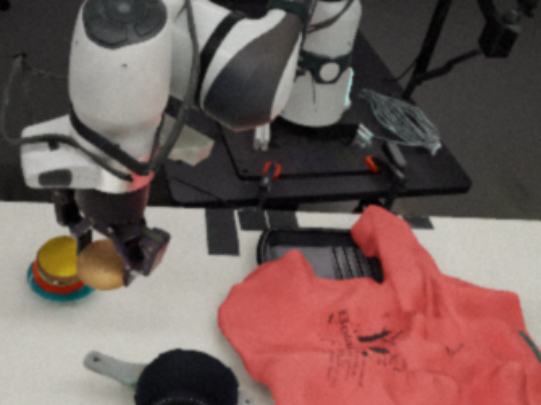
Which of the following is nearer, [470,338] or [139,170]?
[139,170]

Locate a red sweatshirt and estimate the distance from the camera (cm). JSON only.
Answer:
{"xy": [428, 399], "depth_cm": 89.4}

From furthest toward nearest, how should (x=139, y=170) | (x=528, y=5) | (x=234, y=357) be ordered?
(x=528, y=5) > (x=234, y=357) > (x=139, y=170)

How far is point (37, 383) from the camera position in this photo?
0.834 m

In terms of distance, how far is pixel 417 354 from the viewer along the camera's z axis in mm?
936

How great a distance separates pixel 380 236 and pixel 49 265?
0.488 meters

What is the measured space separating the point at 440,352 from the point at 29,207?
639 millimetres

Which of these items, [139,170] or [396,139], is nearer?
[139,170]

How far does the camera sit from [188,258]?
1.039 meters

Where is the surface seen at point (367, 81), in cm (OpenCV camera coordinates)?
(21.9, -27.4, 159.7)

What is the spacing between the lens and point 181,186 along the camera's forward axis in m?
1.208

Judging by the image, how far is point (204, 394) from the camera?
0.848 m

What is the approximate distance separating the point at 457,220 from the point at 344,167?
22.7 cm

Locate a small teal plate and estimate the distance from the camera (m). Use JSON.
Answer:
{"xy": [34, 288], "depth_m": 0.932}

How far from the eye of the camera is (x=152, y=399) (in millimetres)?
834

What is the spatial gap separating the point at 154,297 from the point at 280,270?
0.181 m

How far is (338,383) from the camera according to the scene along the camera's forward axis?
34.06 inches

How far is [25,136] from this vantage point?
655 mm

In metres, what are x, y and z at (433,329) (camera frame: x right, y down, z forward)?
(0.233, 0.183, 1.007)
